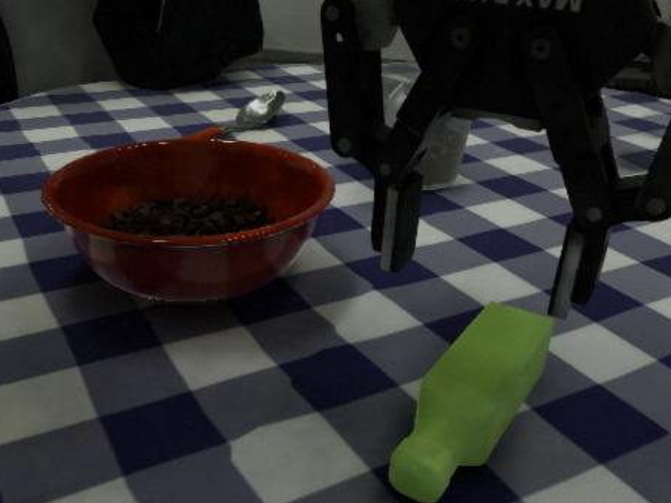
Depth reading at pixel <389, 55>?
1.850 metres

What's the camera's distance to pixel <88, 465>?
0.279 metres

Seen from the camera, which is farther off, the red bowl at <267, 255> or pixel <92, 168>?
pixel <92, 168>

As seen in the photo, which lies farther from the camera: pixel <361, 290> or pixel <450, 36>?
pixel <361, 290>

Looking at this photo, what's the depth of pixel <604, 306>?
0.414 metres

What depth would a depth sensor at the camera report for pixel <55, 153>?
0.610 metres

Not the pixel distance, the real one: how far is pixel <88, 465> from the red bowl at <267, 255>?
0.138 metres

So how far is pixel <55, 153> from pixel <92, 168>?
0.200 metres

